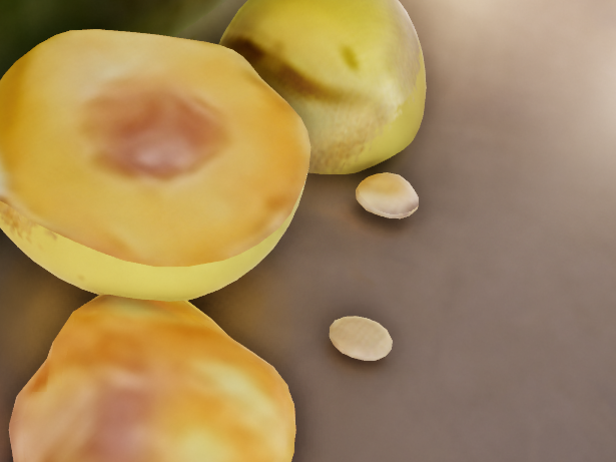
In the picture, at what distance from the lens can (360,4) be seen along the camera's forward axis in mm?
178

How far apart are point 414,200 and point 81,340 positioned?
7.7 cm

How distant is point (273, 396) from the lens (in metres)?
0.12

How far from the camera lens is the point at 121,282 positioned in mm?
123

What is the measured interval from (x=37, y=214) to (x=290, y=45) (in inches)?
2.86

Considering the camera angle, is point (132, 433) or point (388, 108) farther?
point (388, 108)

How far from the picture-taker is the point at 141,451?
10.8 centimetres

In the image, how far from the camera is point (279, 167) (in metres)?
0.14

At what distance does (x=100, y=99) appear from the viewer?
13.9 cm

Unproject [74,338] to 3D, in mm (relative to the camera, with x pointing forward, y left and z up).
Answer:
(121, 34, -16)

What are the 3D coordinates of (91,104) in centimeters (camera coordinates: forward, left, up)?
(13.8, 3.6, 2.1)

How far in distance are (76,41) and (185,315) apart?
0.174 ft

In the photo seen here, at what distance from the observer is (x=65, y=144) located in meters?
0.13

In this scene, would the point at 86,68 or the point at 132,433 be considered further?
the point at 86,68

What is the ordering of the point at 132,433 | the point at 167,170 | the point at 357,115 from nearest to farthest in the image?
the point at 132,433
the point at 167,170
the point at 357,115

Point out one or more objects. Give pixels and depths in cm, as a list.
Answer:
- kernel [374, 197]: 16.8 cm

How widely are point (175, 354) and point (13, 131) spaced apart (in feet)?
0.15

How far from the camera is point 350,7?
176 millimetres
